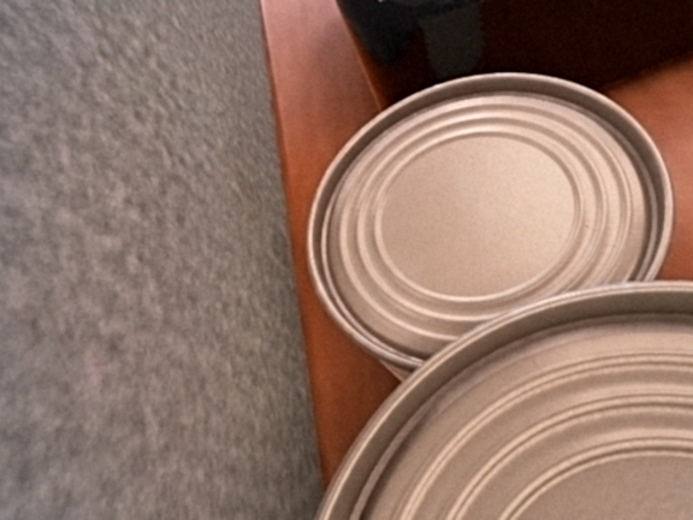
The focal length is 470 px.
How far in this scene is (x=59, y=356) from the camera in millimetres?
69

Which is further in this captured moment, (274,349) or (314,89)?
(314,89)

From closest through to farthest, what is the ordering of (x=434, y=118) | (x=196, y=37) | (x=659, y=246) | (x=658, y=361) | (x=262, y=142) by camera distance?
(x=658, y=361)
(x=659, y=246)
(x=434, y=118)
(x=196, y=37)
(x=262, y=142)

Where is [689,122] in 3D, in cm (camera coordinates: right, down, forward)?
(10.9, -4.4, 13.8)

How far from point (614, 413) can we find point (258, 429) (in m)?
0.087

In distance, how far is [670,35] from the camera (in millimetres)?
140

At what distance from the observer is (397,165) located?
10.3cm

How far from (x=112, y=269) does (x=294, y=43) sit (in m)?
0.190

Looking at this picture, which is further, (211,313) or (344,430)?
(344,430)

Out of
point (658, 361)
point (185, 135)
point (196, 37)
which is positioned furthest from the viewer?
point (196, 37)

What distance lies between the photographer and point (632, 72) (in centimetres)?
15.0

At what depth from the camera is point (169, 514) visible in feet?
0.253

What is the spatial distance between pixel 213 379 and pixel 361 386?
1.96 inches

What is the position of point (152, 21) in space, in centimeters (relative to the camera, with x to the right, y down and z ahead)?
(-5.4, -6.7, 13.6)

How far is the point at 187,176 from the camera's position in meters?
0.123

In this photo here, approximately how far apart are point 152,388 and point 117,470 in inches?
0.60

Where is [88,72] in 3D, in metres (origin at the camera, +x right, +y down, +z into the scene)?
(-0.052, -0.038, 0.099)

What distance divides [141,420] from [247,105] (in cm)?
14.3

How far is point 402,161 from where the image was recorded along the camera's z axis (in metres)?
0.103

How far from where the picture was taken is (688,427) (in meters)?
0.039

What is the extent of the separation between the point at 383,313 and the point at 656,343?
4.9cm

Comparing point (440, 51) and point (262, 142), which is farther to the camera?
point (262, 142)

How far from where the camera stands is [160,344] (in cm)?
9.0
